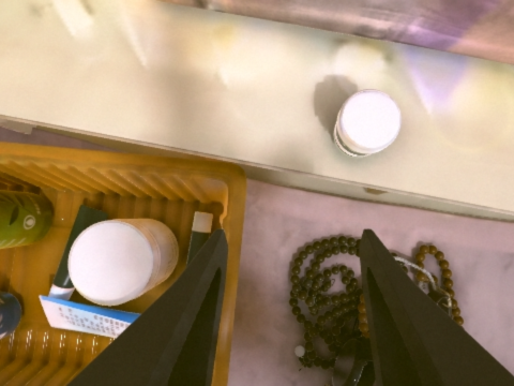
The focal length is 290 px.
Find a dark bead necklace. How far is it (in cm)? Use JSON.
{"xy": [297, 292], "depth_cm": 25.3}
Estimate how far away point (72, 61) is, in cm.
18.2
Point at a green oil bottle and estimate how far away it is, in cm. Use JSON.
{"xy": [8, 220], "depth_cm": 22.1}
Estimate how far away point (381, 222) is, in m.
0.269
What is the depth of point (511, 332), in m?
0.264
